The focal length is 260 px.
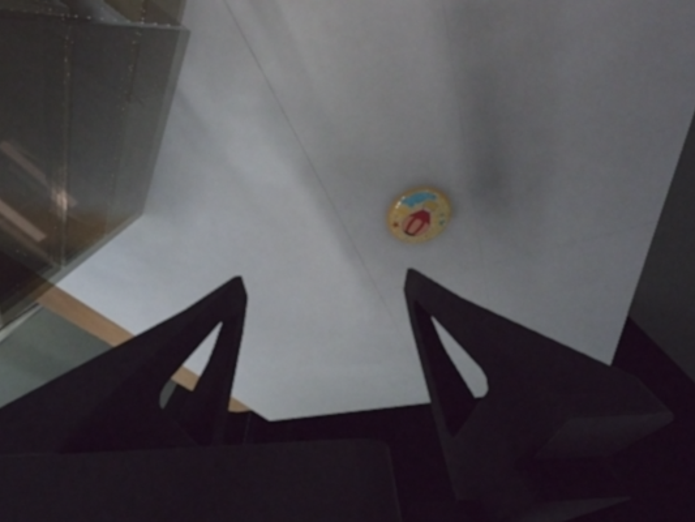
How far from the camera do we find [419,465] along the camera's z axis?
0.976 m

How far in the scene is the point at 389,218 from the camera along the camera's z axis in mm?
184

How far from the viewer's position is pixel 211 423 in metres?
0.086

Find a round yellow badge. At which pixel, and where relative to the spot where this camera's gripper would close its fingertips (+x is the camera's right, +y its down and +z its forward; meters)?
(410, 212), offset (0.052, -0.043, 0.060)

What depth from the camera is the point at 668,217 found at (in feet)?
2.763

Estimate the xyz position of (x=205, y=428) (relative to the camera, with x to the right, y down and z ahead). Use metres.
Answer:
(-0.049, 0.057, 0.085)

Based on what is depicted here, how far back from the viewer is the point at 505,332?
0.217 ft

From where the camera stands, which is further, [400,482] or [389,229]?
[400,482]

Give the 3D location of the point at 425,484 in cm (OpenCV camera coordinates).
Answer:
(26.2, 78.2, 92.7)

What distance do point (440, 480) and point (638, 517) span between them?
48.0cm

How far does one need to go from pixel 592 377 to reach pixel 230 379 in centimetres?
10.6

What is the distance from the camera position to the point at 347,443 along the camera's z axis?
40mm

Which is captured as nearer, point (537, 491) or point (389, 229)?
point (537, 491)

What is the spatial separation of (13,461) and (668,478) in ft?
3.914

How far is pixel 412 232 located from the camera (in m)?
0.190

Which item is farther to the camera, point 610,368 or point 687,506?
point 687,506

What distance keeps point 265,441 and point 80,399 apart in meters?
1.605

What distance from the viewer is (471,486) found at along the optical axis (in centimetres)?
7.7
